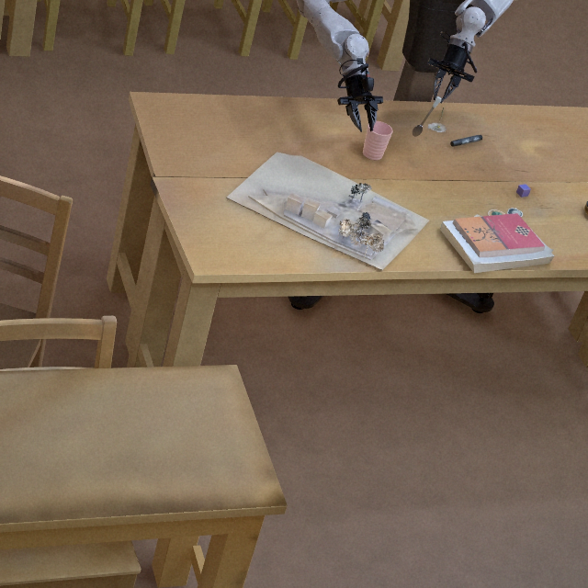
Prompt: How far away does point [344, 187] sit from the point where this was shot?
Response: Estimated at 453 cm.

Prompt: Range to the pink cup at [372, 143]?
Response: It's about 465 cm away.

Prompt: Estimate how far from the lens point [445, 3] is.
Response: Estimated at 481 cm.

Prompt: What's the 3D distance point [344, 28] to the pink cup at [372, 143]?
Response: Around 37 cm.

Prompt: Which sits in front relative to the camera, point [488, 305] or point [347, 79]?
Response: Point [347, 79], I think.

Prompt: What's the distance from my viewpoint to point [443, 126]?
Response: Looks like 491 cm.

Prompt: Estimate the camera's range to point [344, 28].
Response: 458 cm from the camera.

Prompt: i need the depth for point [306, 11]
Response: Close to 469 cm.

